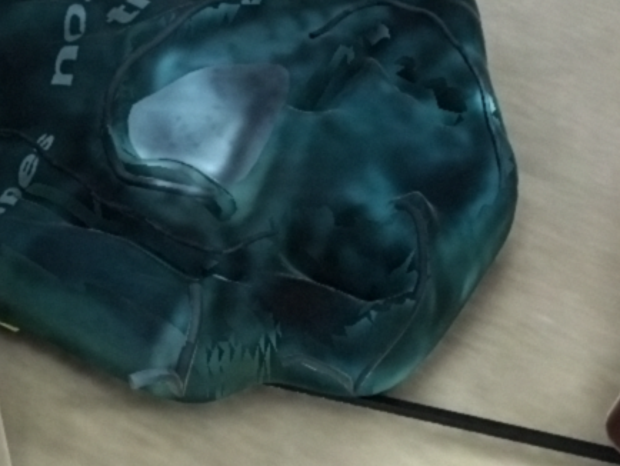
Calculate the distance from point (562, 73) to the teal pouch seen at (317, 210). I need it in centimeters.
11.6 cm.
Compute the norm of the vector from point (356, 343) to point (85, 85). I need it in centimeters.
10.1 cm.
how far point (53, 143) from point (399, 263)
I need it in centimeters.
9.3 cm.
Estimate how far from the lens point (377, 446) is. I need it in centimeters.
30.6 cm.
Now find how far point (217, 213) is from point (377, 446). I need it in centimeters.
7.0 cm.
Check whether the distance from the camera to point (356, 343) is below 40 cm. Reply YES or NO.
YES.
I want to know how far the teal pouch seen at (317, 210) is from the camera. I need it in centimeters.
31.4 cm.
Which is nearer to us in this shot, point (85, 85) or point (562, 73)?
Point (85, 85).
